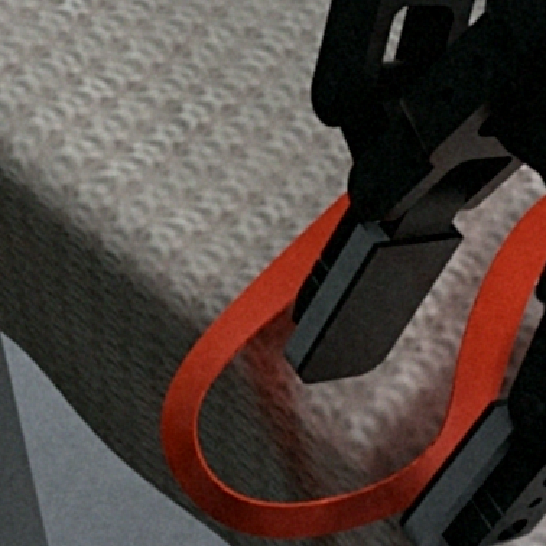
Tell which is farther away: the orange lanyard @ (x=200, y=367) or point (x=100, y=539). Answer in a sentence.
Of the orange lanyard @ (x=200, y=367) and point (x=100, y=539), the more distant from the viewpoint is point (x=100, y=539).
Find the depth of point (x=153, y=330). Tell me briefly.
The depth of point (x=153, y=330) is 45.4 cm.
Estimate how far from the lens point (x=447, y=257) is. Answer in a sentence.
The distance from the camera to point (x=447, y=257) comes out to 37.6 cm.
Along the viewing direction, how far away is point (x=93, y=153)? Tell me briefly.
Measured from the camera, point (x=93, y=153) is 44.8 cm away.
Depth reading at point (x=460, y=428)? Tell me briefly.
The z-distance from the camera to point (x=460, y=428) is 40.0 cm.
